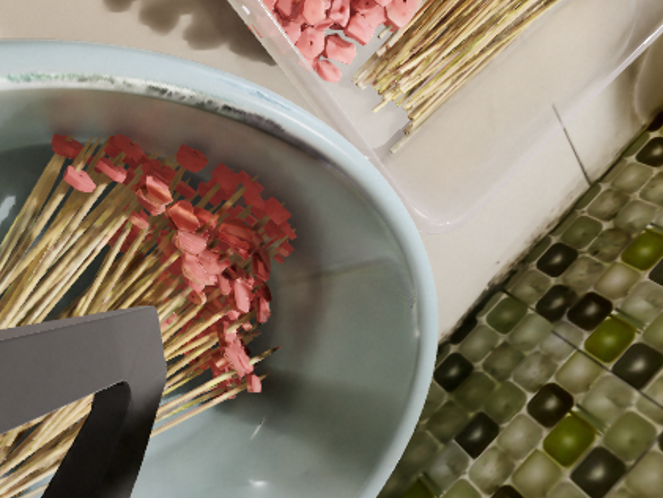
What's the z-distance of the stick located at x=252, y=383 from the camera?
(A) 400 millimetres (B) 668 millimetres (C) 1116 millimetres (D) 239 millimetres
(A)
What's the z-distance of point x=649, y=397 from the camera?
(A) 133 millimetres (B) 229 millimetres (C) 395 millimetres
(C)
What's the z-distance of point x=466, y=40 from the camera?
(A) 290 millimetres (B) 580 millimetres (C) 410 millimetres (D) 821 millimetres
(C)
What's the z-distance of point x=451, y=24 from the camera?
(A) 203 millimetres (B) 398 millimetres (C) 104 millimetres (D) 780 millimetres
(B)
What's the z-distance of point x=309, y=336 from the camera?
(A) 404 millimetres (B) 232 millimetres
(A)
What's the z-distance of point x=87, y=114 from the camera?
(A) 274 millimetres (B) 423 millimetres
(A)
